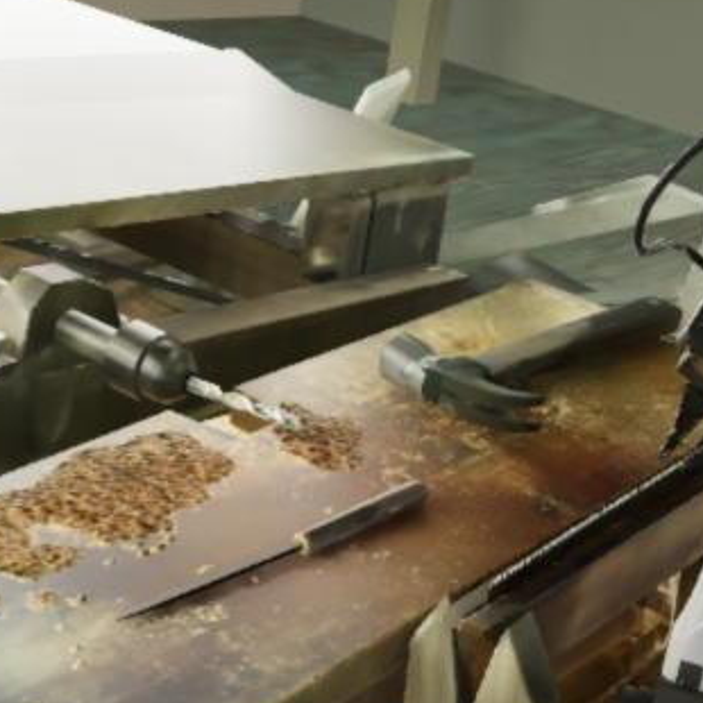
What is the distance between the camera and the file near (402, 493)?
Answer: 111 centimeters
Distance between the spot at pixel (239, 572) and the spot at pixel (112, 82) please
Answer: 91 centimeters
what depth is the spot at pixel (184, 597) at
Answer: 99 centimeters
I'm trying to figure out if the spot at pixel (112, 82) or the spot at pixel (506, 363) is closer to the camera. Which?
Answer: the spot at pixel (506, 363)
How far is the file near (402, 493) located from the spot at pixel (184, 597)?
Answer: 19 centimeters
